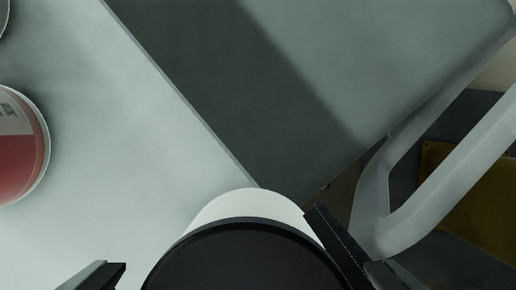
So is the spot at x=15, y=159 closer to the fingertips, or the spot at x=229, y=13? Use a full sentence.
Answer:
For the spot at x=15, y=159 versus the spot at x=229, y=13, the item nearer the tool tip is the spot at x=15, y=159.
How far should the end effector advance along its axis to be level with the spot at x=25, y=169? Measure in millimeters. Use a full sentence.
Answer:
The forward offset of the spot at x=25, y=169 from the gripper's fingertips along the approach axis is 82 millimetres.
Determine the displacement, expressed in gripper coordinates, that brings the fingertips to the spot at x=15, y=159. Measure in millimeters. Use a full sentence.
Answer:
In the end effector's own frame, reaching the spot at x=15, y=159 takes a move of 133 millimetres to the left, 43 millimetres up and 68 millimetres forward.
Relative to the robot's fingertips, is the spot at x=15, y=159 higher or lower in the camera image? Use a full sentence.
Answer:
The spot at x=15, y=159 is higher in the camera image.
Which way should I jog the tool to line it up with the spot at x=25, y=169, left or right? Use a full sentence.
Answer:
To reach the spot at x=25, y=169, the hand has to go left.
